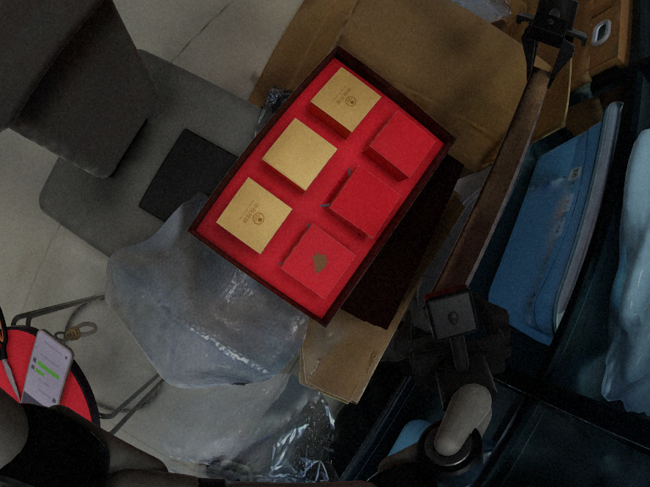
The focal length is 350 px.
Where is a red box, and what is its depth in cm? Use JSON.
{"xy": [316, 257], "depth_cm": 51.1}
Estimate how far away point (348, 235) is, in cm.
57.1
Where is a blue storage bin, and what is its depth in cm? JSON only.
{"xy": [542, 275], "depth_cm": 54.8}
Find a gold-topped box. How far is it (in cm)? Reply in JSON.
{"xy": [259, 217], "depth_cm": 48.8}
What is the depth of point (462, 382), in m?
0.311
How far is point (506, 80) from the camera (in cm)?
62.9
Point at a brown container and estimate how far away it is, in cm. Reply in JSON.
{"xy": [379, 80], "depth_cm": 54.1}
